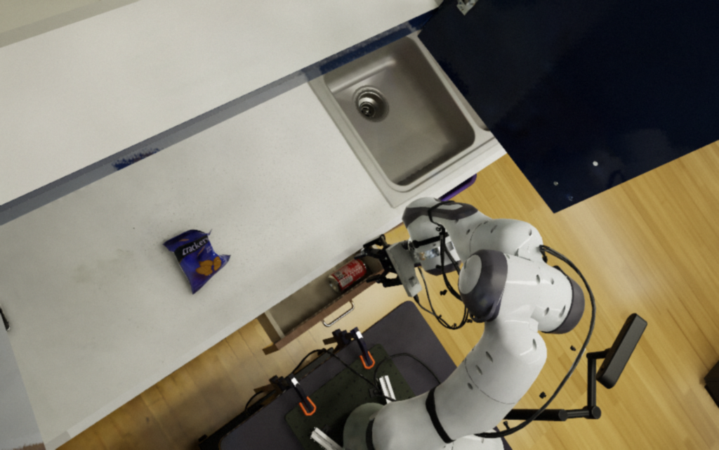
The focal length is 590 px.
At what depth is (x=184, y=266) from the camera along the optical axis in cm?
138.4

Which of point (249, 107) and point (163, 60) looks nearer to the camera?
point (163, 60)

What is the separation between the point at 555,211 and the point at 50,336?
42.66 inches

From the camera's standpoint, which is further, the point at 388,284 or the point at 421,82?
the point at 421,82

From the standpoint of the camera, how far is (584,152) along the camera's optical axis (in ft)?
3.293

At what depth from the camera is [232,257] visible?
147.1 centimetres

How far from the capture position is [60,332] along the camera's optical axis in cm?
129.2

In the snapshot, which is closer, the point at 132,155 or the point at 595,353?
the point at 132,155

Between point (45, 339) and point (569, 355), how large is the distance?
226.5cm

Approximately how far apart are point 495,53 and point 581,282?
216.5 cm

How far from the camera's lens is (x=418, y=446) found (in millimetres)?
1020

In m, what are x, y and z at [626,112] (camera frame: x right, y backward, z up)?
(0.406, -0.903, 0.170)

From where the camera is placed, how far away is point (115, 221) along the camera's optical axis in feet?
4.580

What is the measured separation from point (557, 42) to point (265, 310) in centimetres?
90.9

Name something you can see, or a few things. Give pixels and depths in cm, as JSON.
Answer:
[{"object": "blue snack bag", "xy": [193, 254], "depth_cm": 138.1}, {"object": "red can", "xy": [353, 272], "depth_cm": 169.1}]

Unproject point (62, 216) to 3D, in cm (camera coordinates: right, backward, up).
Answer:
(-67.9, -135.8, 2.0)

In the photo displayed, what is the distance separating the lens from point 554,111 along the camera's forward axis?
1.001 m

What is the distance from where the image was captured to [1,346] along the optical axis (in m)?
0.684
